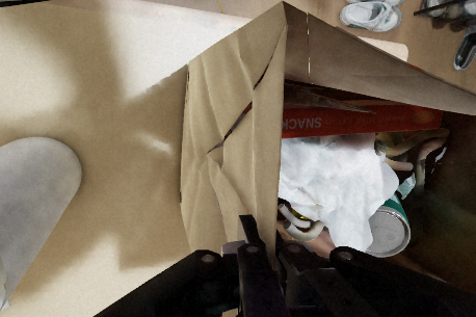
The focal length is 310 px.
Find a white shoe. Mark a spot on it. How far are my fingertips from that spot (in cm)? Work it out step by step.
Where the fingertips would meet: pixel (253, 232), depth ~ 17.0 cm
White shoe: pixel (386, 12), depth ~ 120.6 cm
Forward = object depth - fingertip depth = 120.6 - 17.0 = 103.6 cm
Right of the fingertips ~ 66.1 cm
Down from the fingertips ~ -66.3 cm
Total distance = sqrt(forward**2 + right**2 + down**2) = sqrt(103.6**2 + 66.1**2 + (-66.3)**2) = 139.6 cm
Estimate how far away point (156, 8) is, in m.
0.433
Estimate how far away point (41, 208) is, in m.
0.273
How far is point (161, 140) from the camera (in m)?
0.476
